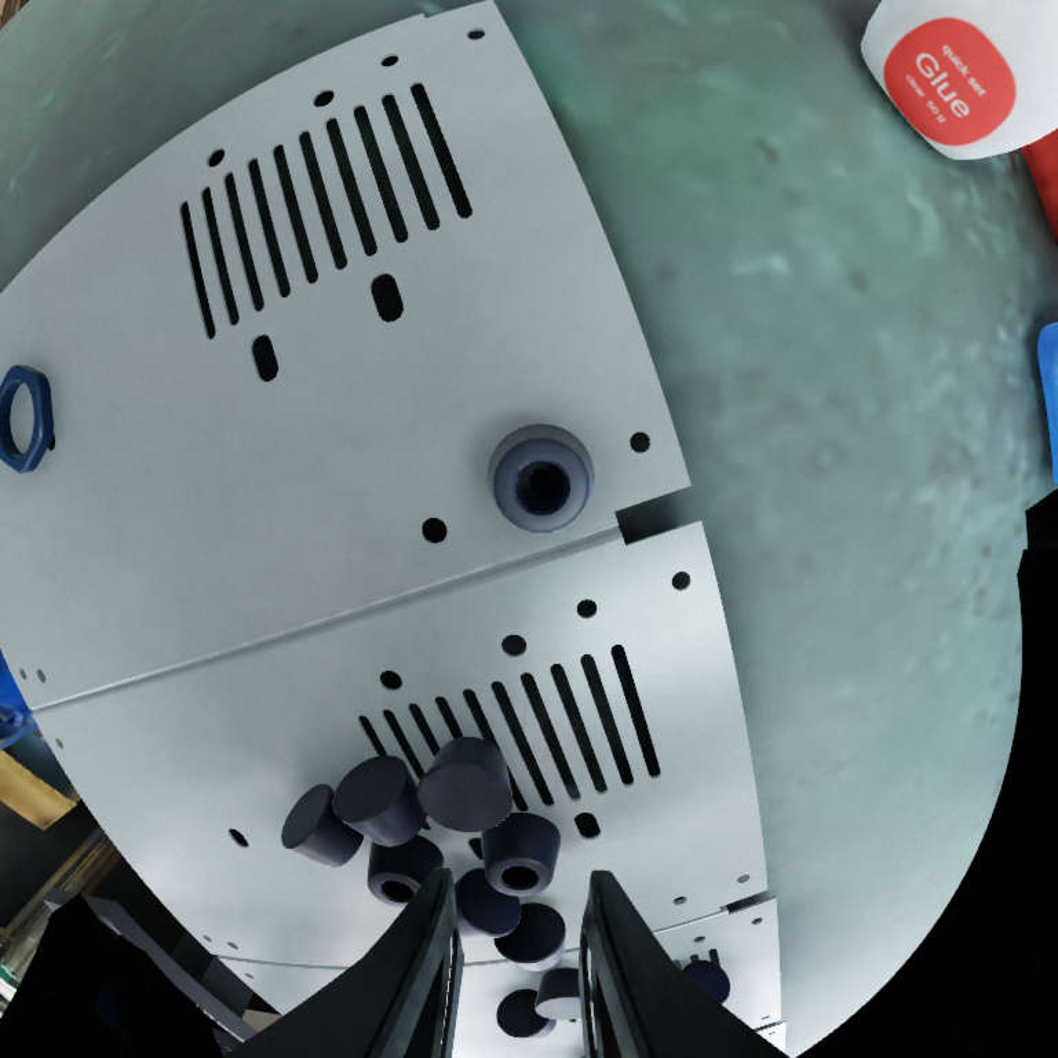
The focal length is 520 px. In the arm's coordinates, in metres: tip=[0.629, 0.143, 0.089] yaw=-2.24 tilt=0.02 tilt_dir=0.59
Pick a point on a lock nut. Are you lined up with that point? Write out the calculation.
Lock nut: at (26, 376)
Where the gripper would land: (520, 839)
Error right in the image ≈ -0.119 m
Error up in the image ≈ 0.111 m
Image right, in the arm's axes = (cos(yaw), sin(yaw)) = (cos(-2.24), sin(-2.24)) = (-0.620, -0.784)
Image up, in the arm's axes = (-sin(yaw), cos(yaw)) = (0.784, -0.620)
Move = error right × image right + error up × image up = -0.119 × (-0.620, -0.784) + 0.111 × (0.784, -0.620) = (0.161, 0.024) m
New position = tip + move = (0.629, 0.143) + (0.161, 0.024) = (0.790, 0.167) m
Length of the move = √(0.161² + 0.024²) = 0.163 m
Lined up (within 0.02 m)? 0.163 ≥ 0.02, so no
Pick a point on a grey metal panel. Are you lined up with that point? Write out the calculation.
Grey metal panel: at (192, 498)
Where the gripper would land: (520, 839)
Error right in the image ≈ -0.066 m
Error up in the image ≈ 0.079 m
Image right, in the arm's axes = (cos(yaw), sin(yaw)) = (cos(-2.24), sin(-2.24)) = (-0.620, -0.784)
Image up, in the arm's axes = (-sin(yaw), cos(yaw)) = (0.784, -0.620)
Move = error right × image right + error up × image up = -0.066 × (-0.620, -0.784) + 0.079 × (0.784, -0.620) = (0.103, 0.003) m
New position = tip + move = (0.629, 0.143) + (0.103, 0.003) = (0.732, 0.146) m
Length of the move = √(0.103² + 0.003²) = 0.103 m
Lined up (within 0.02 m)? 0.103 ≥ 0.02, so no
